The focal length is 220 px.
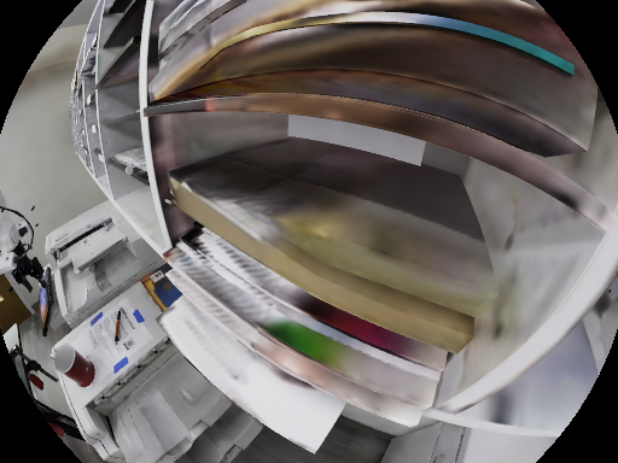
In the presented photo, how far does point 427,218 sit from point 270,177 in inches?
4.45

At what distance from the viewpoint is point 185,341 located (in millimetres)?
121

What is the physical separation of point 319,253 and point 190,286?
10.7 cm

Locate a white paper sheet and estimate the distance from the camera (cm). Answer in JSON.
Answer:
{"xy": [101, 347], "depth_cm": 38.0}

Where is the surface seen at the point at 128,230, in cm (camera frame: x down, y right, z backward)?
(-0.2, -65.6, -62.7)

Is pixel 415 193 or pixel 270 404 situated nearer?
pixel 270 404

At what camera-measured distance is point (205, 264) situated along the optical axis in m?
0.152

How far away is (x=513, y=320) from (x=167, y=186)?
0.753 ft

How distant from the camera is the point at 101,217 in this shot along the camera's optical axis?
2.233ft

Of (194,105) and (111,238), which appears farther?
(111,238)

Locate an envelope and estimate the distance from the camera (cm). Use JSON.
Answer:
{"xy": [377, 303], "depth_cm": 9.1}

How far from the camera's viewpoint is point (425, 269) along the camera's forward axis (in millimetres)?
83

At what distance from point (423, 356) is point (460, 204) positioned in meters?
0.122

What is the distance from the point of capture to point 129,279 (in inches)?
23.54

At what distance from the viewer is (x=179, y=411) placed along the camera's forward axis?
0.331 metres

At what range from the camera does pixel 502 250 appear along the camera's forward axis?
0.099 meters

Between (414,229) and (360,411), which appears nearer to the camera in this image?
(414,229)

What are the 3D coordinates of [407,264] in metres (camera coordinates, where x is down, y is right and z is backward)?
(0.014, 0.041, -0.087)

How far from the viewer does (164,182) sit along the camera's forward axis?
14.4 centimetres
